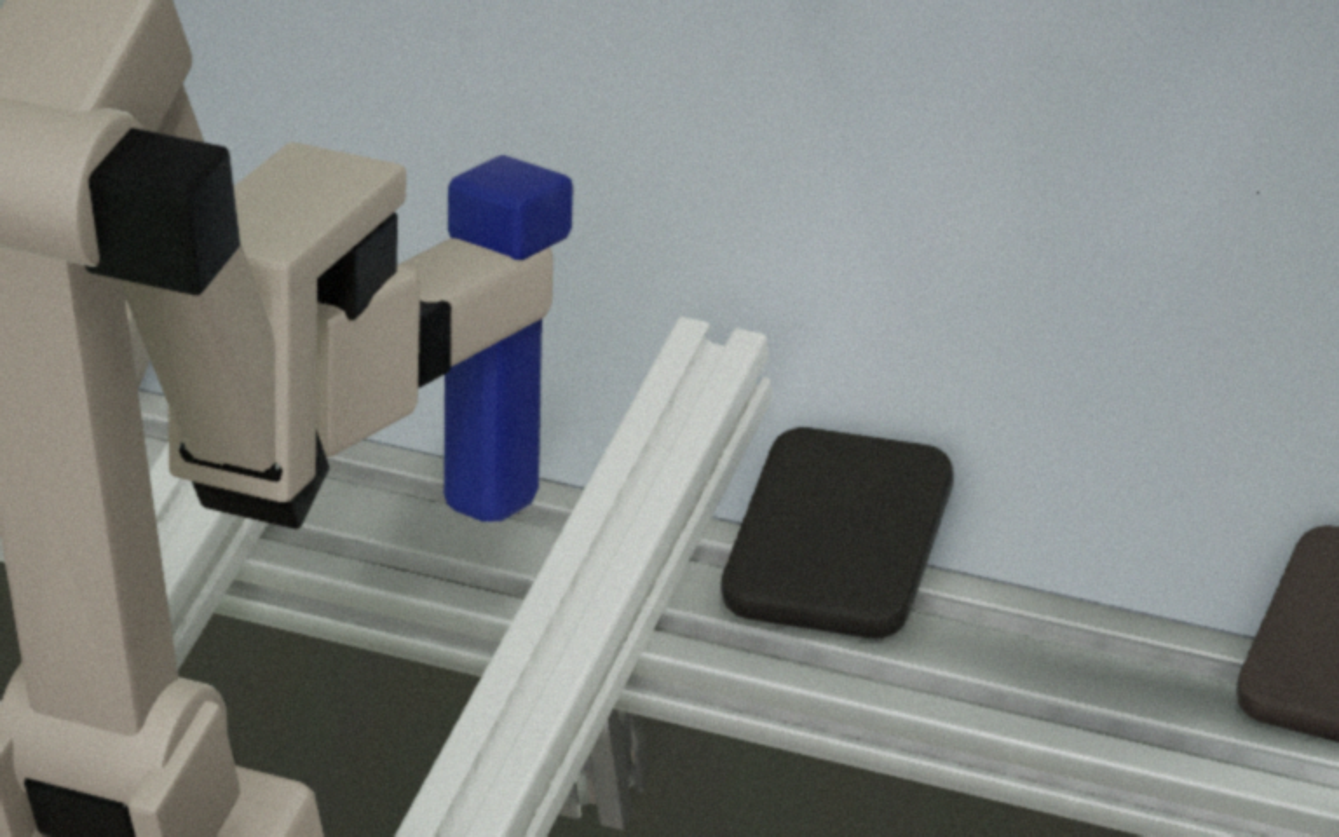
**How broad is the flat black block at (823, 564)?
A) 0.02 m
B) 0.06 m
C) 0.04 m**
B)

